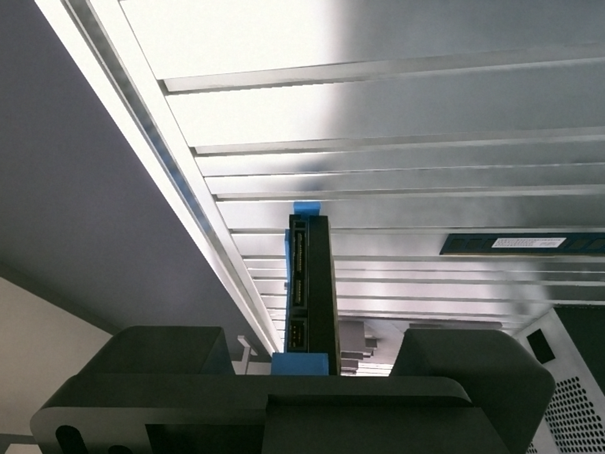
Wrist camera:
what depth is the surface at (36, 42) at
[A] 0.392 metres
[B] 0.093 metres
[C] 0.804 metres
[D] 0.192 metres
C
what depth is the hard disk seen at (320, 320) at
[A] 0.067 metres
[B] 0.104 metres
B
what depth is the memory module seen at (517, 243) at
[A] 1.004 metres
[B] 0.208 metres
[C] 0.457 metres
B
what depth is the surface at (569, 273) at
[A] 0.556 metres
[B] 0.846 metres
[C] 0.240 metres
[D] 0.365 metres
C
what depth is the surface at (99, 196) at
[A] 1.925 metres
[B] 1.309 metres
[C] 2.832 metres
B
